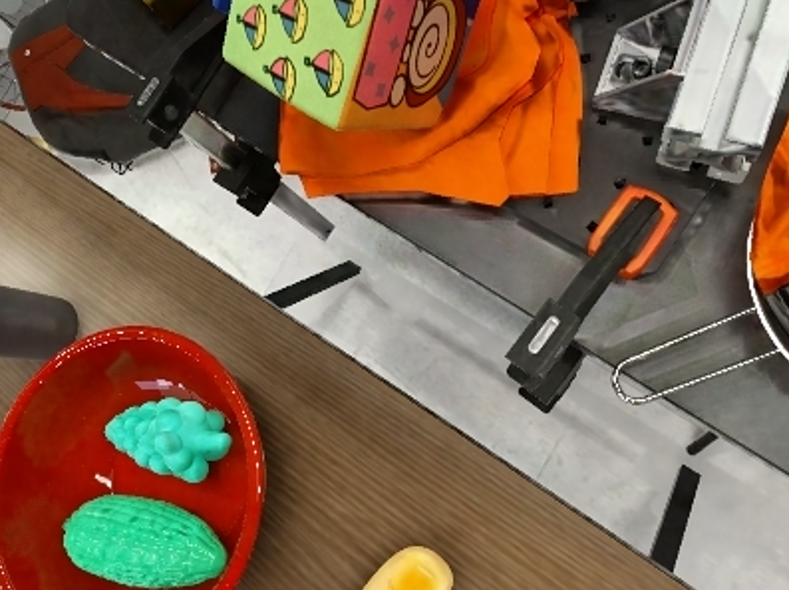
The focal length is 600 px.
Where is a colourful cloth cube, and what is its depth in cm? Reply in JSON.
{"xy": [316, 10], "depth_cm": 24.0}
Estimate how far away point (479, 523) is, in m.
0.298
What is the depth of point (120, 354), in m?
0.320
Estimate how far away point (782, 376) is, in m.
0.271
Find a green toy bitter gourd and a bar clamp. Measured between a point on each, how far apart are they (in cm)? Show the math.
Green toy bitter gourd: pixel (175, 547), depth ≈ 29.4 cm
Bar clamp: pixel (531, 362), depth ≈ 25.4 cm
Gap across the image ≈ 19.2 cm
Depth gap = 29.4 - 25.4 = 4.0 cm
Distance = √(gap across the image² + depth gap²) = √(19.2² + 4.0²) = 19.6 cm
